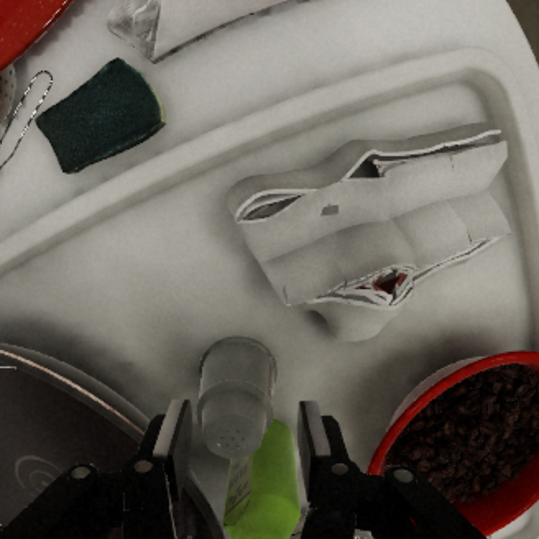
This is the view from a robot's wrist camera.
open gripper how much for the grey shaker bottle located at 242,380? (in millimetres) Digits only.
37
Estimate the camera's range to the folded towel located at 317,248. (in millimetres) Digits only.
198
